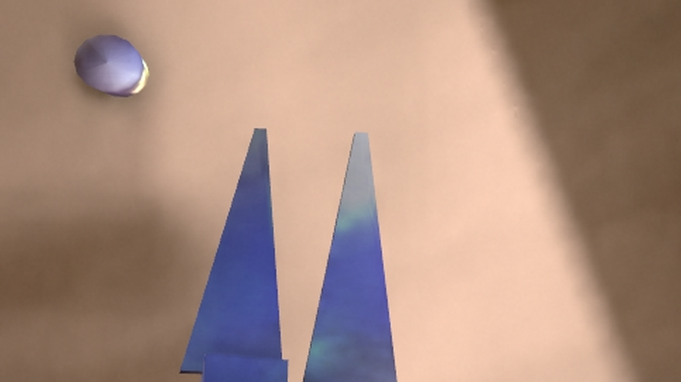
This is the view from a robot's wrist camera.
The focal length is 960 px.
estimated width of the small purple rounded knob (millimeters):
19
